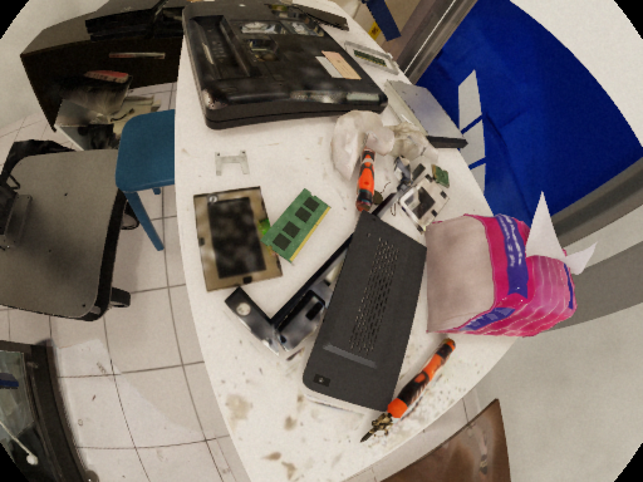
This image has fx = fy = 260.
Between the green ram module seen at column 295, row 226 and the dark grey vented cover seen at column 363, row 374, what's closest to the camera? Tell me briefly.
=> The dark grey vented cover is the nearer one.
Between the blue stool seen at column 138, row 144 and the flat rectangular panel seen at column 217, row 217, what's closest to the camera? Tell me briefly.
=> The flat rectangular panel is the nearer one.
Between the spot at column 253, row 269 and the spot at column 575, row 231, what's closest to the camera? Tell me briefly.
=> The spot at column 253, row 269 is the nearer one.
Between the spot at column 314, row 279 and the spot at column 420, row 202, what's closest to the camera? Tell me briefly.
=> The spot at column 314, row 279 is the nearer one.
distance from camera to the pink tissue pack seen at column 520, row 296? Tell me briefly.
=> It's roughly 156 mm from the lens.
I'd like the distance from the camera to the spot at column 525, row 310. Tell me briefly.
=> I'd say 167 mm.
